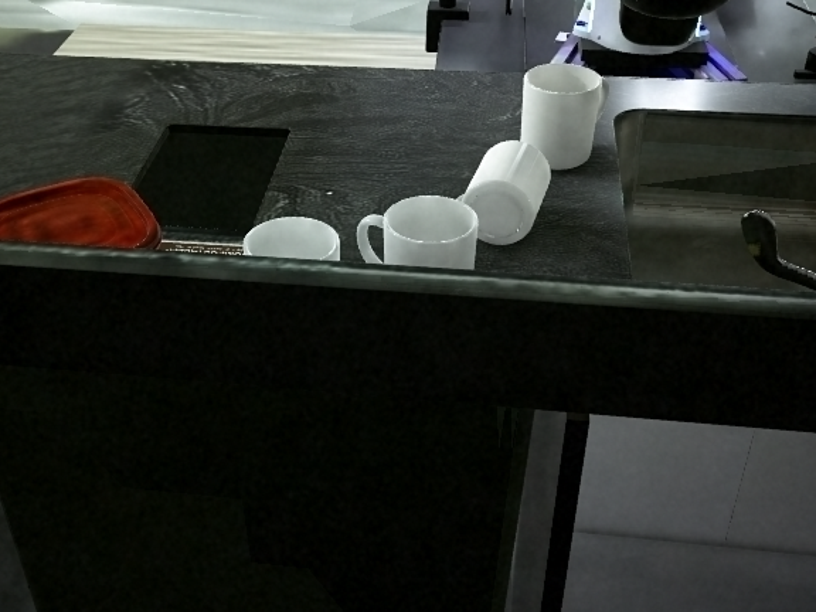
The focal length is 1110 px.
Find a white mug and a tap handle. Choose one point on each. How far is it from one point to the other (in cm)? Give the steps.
White mug: pixel (505, 189), depth ≈ 101.6 cm
Tap handle: pixel (762, 251), depth ≈ 89.7 cm
Difference across the image ≈ 19.7 cm
Depth difference = 101.6 − 89.7 = 11.9 cm
Straight-line distance = √(difference across the image² + depth difference²) = √(19.7² + 11.9²) = 23.0 cm
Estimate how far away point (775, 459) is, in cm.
161.7
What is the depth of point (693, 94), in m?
1.312
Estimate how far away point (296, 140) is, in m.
1.246
